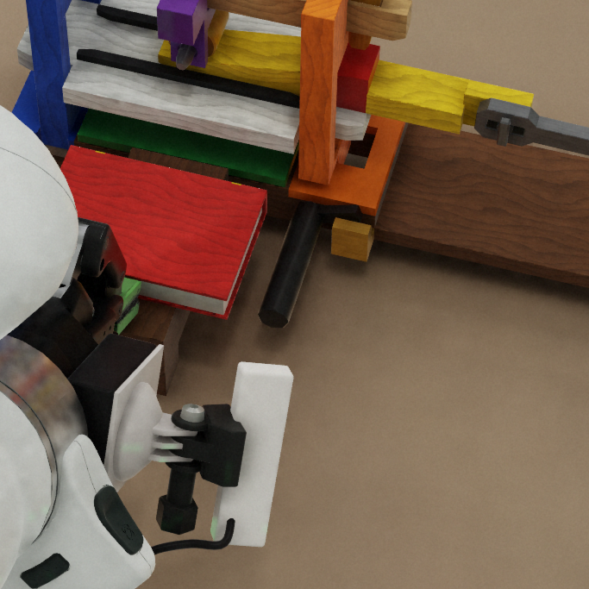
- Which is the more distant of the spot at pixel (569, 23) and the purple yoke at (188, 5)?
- the spot at pixel (569, 23)
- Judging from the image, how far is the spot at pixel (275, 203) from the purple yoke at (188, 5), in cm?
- 13.6 cm
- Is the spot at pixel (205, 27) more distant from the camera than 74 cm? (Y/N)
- Y
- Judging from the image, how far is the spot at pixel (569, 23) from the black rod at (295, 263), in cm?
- 25.4 cm
